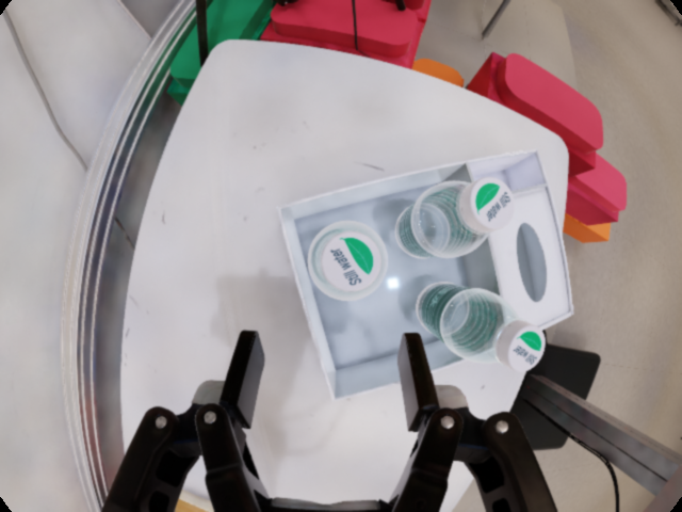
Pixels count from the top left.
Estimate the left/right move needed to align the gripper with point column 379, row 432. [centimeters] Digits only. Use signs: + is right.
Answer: 5.7
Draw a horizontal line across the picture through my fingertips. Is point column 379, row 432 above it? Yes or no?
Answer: No
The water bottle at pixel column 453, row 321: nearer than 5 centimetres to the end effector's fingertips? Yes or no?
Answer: No
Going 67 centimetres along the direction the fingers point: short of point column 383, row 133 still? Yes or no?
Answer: No
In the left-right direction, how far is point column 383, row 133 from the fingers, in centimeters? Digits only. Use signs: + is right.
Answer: 5.8
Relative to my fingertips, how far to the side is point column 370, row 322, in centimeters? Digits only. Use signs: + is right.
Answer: 4.0
